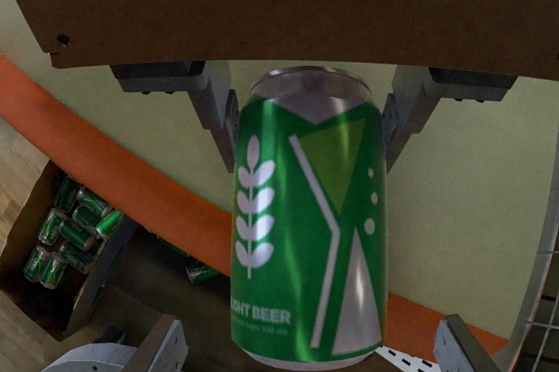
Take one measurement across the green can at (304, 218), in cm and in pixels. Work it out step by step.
True span ≈ 5.7 cm
Opposite edges: (232, 218), (387, 218)
Span in pixels = 387 − 232 = 155 px
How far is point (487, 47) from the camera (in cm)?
7.8
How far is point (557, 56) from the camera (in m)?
0.079
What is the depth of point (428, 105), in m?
0.111
